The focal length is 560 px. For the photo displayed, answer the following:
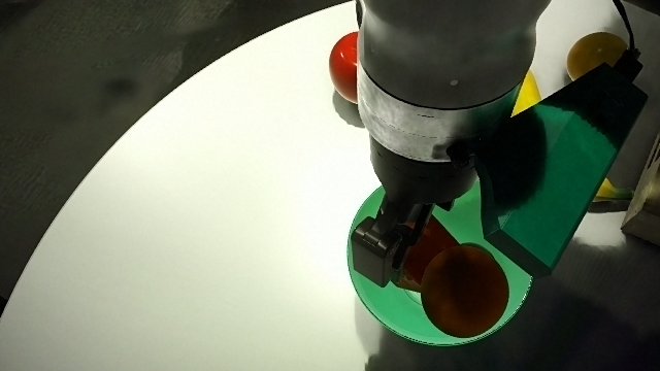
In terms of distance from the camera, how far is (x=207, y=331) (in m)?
0.543

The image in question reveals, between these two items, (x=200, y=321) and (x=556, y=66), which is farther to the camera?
(x=556, y=66)

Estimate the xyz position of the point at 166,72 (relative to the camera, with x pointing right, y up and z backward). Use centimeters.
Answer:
(-46.5, 32.1, -159.7)

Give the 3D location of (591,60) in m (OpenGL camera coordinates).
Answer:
(0.263, 0.126, -0.563)

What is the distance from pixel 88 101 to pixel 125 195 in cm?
110.3

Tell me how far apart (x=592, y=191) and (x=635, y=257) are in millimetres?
286

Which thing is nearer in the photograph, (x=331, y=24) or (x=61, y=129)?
(x=331, y=24)

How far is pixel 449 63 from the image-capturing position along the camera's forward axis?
245mm

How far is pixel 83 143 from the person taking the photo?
1.526 m

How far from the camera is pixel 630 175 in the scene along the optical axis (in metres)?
0.562

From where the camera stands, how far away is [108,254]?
585 millimetres

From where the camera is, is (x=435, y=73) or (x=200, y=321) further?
(x=200, y=321)

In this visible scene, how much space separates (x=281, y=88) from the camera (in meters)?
0.646

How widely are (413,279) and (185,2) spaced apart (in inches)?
57.52

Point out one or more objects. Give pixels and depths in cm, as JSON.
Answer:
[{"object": "orange fruit", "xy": [465, 309], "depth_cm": 41.8}]

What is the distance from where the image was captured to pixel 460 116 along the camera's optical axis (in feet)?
0.891

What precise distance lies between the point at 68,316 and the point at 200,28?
49.09 inches

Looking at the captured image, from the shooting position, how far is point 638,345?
49.9cm
